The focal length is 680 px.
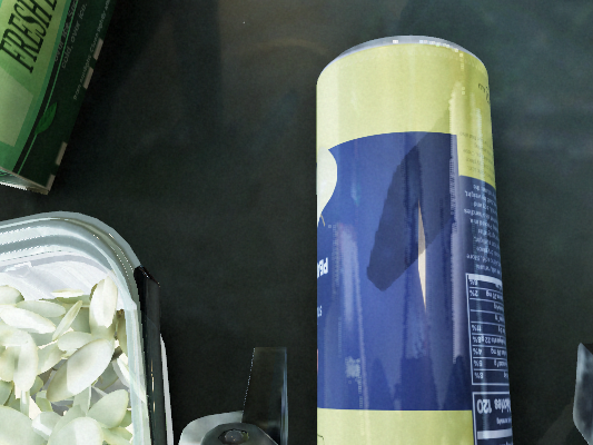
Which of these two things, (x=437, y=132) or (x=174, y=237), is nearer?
(x=437, y=132)

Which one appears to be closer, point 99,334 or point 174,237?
point 99,334

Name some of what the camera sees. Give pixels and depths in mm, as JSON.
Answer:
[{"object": "seed", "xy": [91, 358], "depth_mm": 222}]

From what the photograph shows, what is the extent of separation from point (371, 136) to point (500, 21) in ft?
0.31

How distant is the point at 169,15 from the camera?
0.957ft

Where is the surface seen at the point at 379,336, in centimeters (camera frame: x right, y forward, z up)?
(2.3, 18.2, -3.1)

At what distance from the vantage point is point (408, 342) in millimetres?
179

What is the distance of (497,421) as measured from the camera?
181 mm

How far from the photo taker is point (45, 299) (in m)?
0.24

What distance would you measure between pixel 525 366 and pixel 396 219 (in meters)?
0.08

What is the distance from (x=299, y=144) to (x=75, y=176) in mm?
97

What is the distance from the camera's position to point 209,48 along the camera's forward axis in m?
0.28

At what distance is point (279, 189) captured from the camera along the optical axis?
10.25 inches

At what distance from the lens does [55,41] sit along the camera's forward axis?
0.27 m

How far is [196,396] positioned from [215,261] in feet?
0.17

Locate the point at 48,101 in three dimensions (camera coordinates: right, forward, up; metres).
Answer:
(-0.098, 0.269, 0.048)

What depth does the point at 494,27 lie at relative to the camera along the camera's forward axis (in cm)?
25.4
